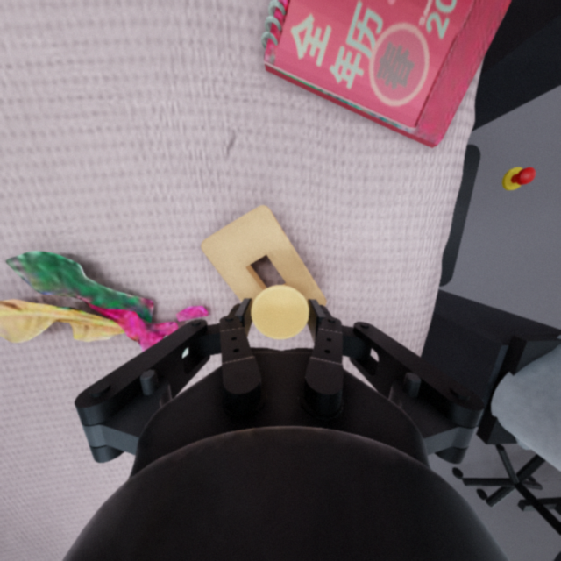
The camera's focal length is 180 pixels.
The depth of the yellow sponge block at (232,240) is 15.8 cm.
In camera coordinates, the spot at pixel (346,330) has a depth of 11.1 cm.
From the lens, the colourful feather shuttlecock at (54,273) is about 17.1 cm away.
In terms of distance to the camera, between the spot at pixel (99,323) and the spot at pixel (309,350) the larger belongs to the spot at pixel (99,323).
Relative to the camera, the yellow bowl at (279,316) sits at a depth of 16.9 cm.
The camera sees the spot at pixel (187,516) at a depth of 1.9 cm.
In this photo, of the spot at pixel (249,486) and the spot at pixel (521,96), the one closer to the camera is the spot at pixel (249,486).
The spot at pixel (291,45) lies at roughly 14.0 cm from the camera.
